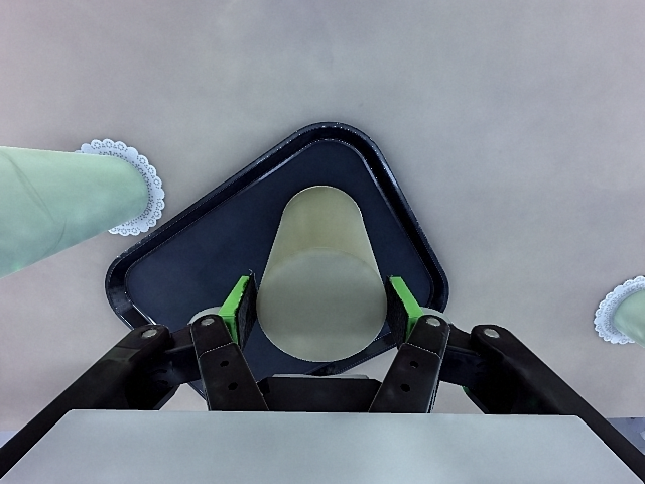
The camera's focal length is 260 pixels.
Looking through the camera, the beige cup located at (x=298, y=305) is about 4.9 inches away.
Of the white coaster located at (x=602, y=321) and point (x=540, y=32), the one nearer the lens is point (x=540, y=32).
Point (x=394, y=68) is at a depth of 9.2 inches.
